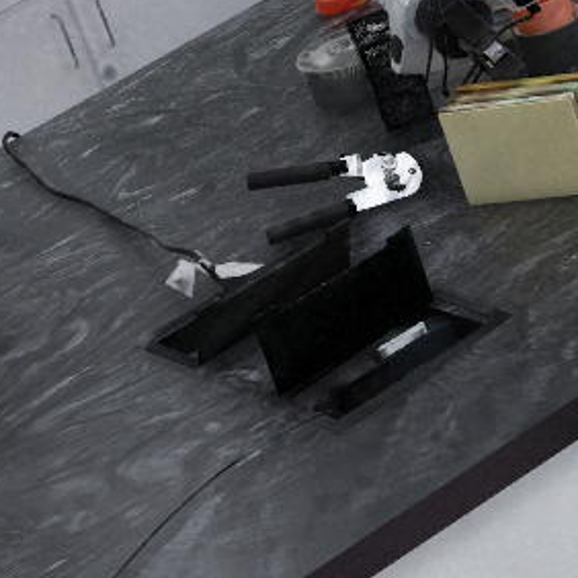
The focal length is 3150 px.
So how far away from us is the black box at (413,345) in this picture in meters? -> 3.12
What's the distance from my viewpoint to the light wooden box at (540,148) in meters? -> 3.28
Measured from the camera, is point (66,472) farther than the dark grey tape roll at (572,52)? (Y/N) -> N
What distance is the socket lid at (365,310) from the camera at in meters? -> 3.13
